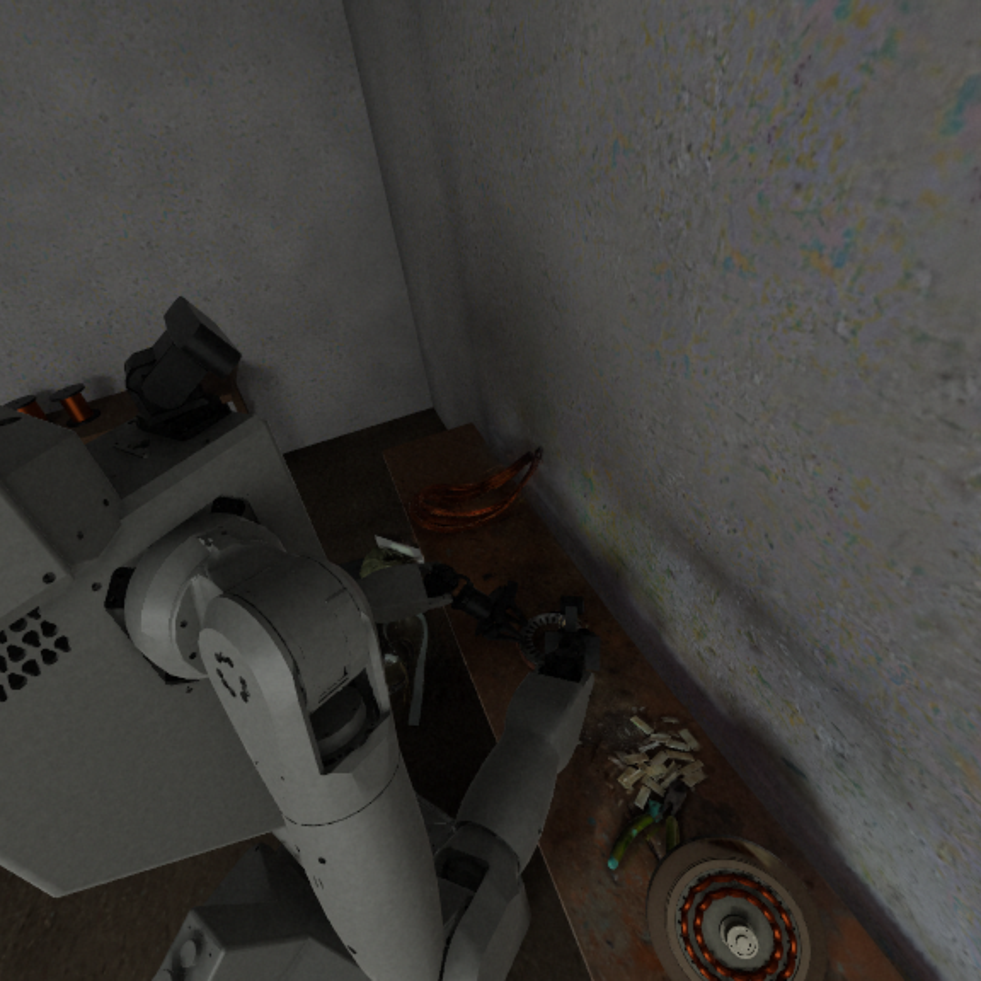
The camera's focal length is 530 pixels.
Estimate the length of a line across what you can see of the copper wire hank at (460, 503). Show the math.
True span: about 35.7 cm
Edge pixels: (413, 520), (529, 479)
Span in pixels = sqrt((529 - 413)^2 + (520 - 479)^2) = 123 px
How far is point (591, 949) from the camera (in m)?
0.748
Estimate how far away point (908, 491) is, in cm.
51.7
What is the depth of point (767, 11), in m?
0.504
